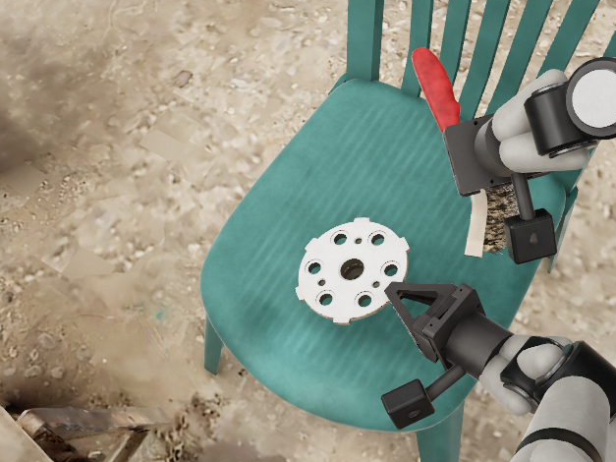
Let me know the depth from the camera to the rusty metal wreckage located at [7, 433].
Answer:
1.09 meters or so.
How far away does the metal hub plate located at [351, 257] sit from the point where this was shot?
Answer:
About 1.11 meters from the camera.
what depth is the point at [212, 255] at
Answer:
Around 1.21 meters.
